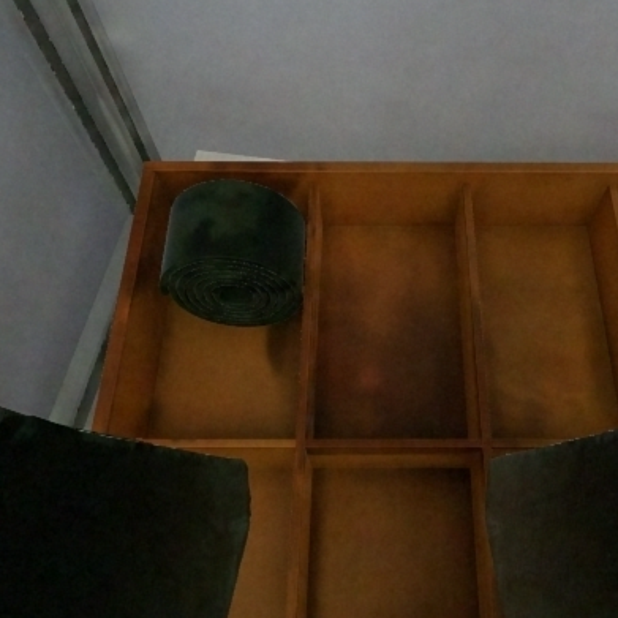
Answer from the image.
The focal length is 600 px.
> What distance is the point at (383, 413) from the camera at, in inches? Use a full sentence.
From where the picture was taken, the point at (383, 413) is about 11.3 in away.
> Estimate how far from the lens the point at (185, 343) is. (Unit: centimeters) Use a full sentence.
The point at (185, 343) is at a depth of 31.8 cm.
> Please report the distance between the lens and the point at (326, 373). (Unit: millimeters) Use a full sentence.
Along the camera's viewing axis, the point at (326, 373) is 302 mm out.
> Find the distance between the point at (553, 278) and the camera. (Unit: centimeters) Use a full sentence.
The point at (553, 278) appears at a camera distance of 31.6 cm.
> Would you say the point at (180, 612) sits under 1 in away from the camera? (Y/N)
N
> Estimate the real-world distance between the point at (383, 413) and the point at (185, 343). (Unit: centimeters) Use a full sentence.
In the real scene, the point at (383, 413) and the point at (185, 343) are separated by 10.8 cm, point to point.
